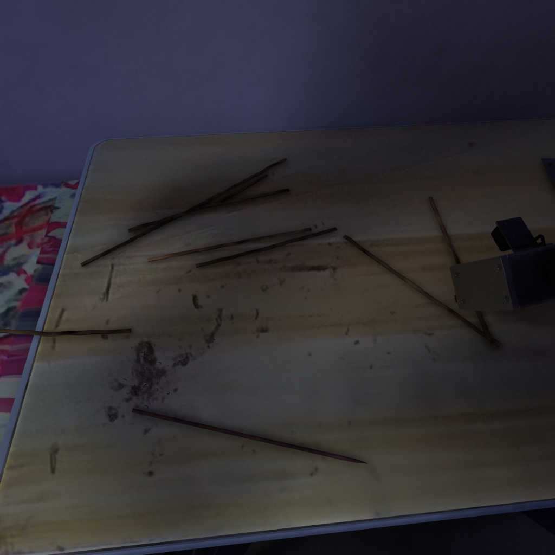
| the spot at (91, 12) depth (from camera) (inches) | 22.8 |
| estimated depth of the spot at (98, 113) (inches) | 27.0 |
| the loose stick located at (120, 245)/the spot at (460, 318) farther from lens | loose stick located at (120, 245) |
| dist the spot at (435, 55) to the long thin wooden stick located at (447, 309) (inches) | 16.8 |
| greater camera distance (the spot at (443, 76), the long thin wooden stick located at (447, 309)) | spot at (443, 76) |
